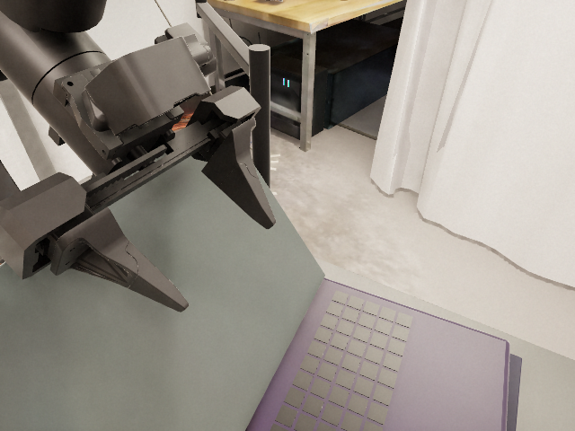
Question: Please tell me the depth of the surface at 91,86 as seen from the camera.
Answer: Roughly 8.3 inches.

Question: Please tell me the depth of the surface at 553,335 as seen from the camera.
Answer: Roughly 63.4 inches.

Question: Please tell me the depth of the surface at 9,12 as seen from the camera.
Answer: Roughly 8.2 inches.

